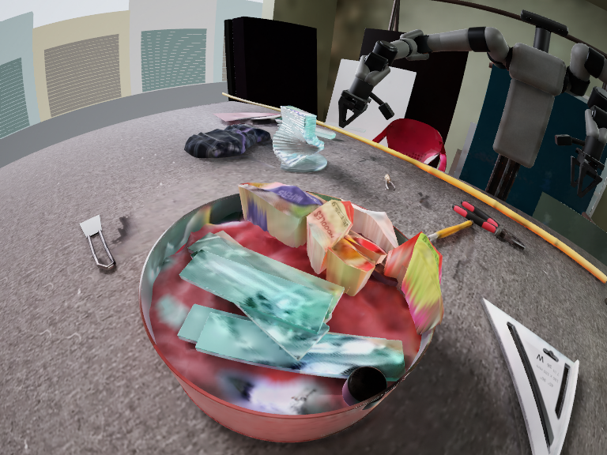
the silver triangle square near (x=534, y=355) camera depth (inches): 8
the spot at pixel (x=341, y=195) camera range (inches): 19
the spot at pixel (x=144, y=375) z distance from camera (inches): 7
